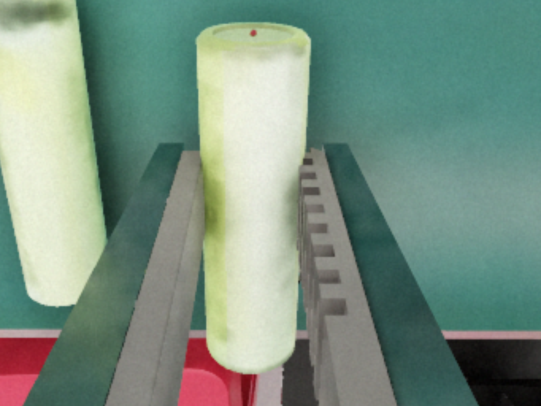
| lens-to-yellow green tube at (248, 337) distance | 8.1cm |
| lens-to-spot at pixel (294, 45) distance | 6.1cm |
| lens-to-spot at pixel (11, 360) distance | 51.8cm |
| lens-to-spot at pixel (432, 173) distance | 9.7cm |
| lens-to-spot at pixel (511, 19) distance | 8.4cm |
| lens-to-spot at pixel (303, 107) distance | 6.7cm |
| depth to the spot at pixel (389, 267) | 5.1cm |
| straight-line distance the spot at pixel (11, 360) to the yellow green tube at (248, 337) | 51.6cm |
